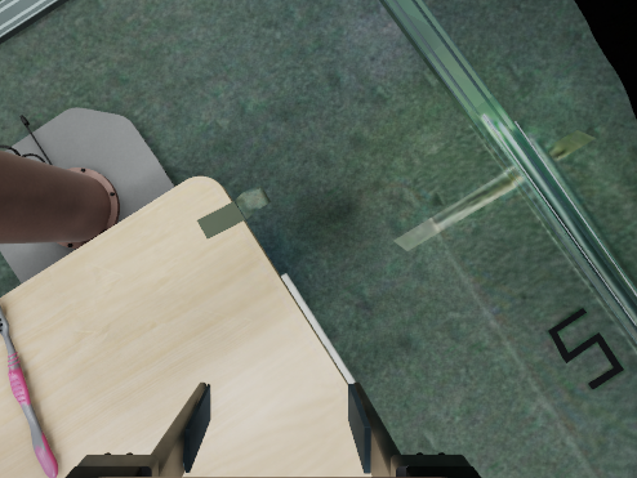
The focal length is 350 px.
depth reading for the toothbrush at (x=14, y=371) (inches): 12
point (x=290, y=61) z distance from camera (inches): 36
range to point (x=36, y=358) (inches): 13
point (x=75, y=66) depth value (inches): 35
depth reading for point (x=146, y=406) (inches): 13
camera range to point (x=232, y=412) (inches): 13
